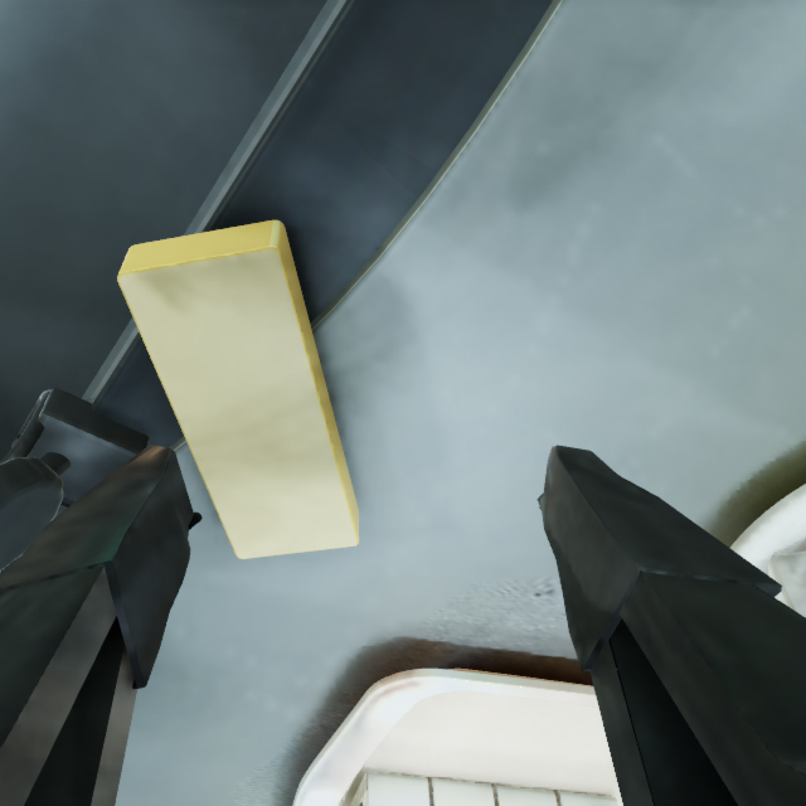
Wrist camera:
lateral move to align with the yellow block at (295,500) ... left: 1.3 cm
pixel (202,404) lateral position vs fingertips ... left: 3.1 cm
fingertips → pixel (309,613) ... 10.1 cm
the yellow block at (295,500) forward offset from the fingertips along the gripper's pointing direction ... 3.2 cm
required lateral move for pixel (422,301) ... right
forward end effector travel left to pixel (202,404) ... 2.9 cm
